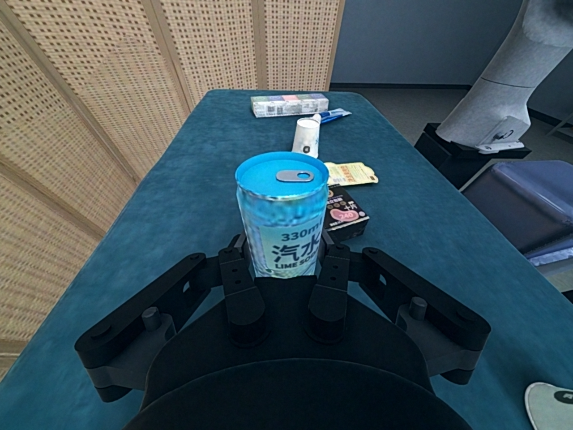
[request] How far from the camera would you say the spot at x=481, y=175 is, in cm?
[reply] 46cm from the camera.
[request] How far is the spot at x=148, y=343 located from the spot at x=408, y=329, in cm?
[reply] About 9cm, straight-line.
[request] Is the spot at x=240, y=107 located more distant from the camera compared to the spot at x=408, y=329?
[reply] yes
